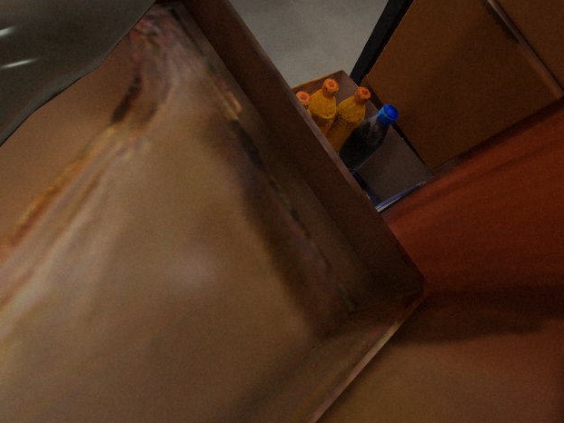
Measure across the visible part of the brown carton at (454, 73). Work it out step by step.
Actual size ≈ 30.1 cm
Edges: (408, 8), (498, 133)
Apparent size = √((498 − 408)² + (133 − 8)²) = 154 px
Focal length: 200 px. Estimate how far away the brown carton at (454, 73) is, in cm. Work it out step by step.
Depth = focal length × actual size / apparent size = 200 × 30.1 / 154 = 39.1 cm
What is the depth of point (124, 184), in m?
0.113
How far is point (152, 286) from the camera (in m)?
0.106
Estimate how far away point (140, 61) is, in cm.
13.2
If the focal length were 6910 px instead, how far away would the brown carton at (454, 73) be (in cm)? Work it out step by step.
Depth = focal length × actual size / apparent size = 6910 × 30.1 / 154 = 1350.6 cm
